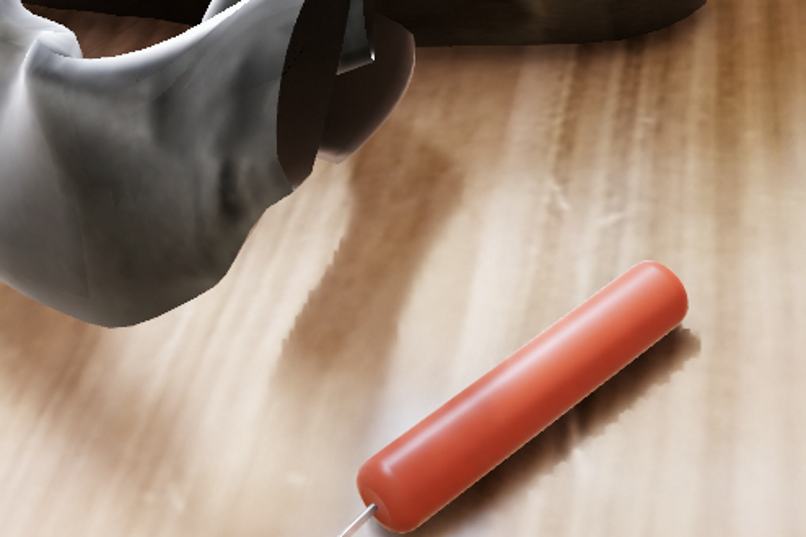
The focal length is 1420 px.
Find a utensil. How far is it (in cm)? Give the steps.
Position in the image: (650, 311)
Edges: (456, 394), (504, 460)
Apparent size = sqrt((504 - 456)**2 + (460 - 394)**2) = 82 px
True size ~ 1.4 cm
Distance from the camera = focal length * true size / apparent size = 1420 * 1.4 / 82 = 24.2 cm
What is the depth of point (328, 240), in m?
0.302
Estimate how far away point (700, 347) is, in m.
0.266
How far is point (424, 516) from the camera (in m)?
0.233
